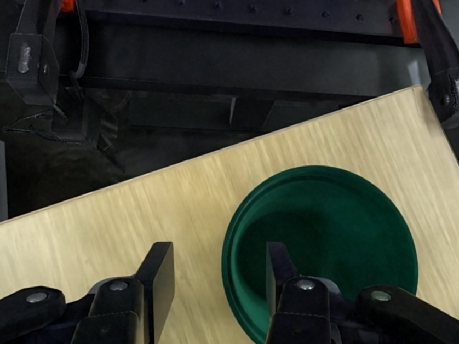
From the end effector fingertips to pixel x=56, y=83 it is 17.0 cm.
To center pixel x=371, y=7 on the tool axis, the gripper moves 10.4 cm to the right and 13.2 cm up.
